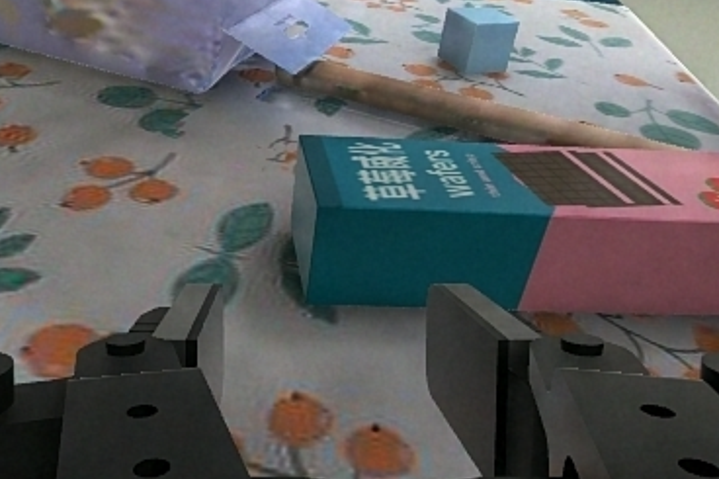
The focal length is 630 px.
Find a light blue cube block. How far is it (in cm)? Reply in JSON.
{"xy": [475, 34], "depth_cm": 41.7}
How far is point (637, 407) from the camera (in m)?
0.051
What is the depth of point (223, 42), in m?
0.363
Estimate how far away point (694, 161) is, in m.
0.254
